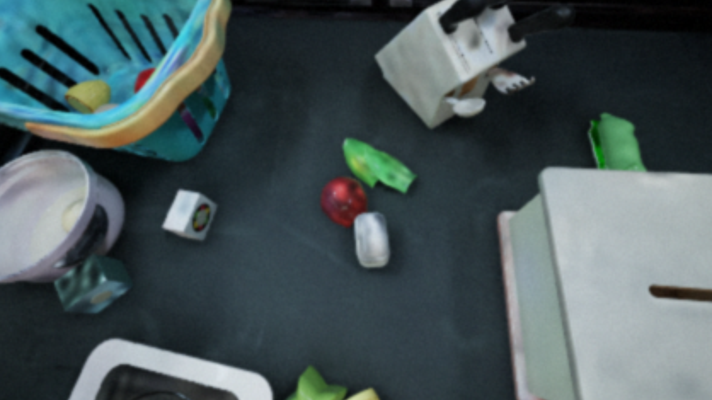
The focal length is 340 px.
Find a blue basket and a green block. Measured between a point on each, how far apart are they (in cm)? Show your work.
Blue basket: pixel (11, 21), depth: about 34.9 cm
Green block: pixel (101, 281), depth: about 28.7 cm
Gap across the image: about 28.2 cm
Depth gap = 34.9 - 28.7 = 6.2 cm
Total distance = sqrt(gap across the image^2 + depth gap^2) = sqrt(28.2^2 + 6.2^2) = 28.9 cm
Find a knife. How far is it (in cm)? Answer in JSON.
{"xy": [450, 22], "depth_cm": 24.8}
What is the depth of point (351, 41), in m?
0.439
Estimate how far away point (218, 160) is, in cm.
37.5
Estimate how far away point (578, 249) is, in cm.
20.2
